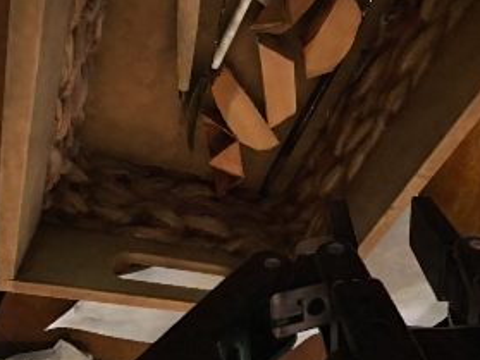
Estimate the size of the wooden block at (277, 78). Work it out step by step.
Actual size ≈ 5.3 cm
Edge pixels: (273, 38), (283, 120)
Size in the image = √((283 − 273)² + (120 − 38)²) = 83 px
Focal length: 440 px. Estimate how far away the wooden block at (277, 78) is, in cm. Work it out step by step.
Depth = focal length × actual size ÷ size in the image = 440 × 5.3 ÷ 83 = 28.1 cm
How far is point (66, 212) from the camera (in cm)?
27.8
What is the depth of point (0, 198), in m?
0.197
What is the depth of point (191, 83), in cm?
29.4
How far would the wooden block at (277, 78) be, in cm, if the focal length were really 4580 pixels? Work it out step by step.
Depth = focal length × actual size ÷ size in the image = 4580 × 5.3 ÷ 83 = 292.5 cm
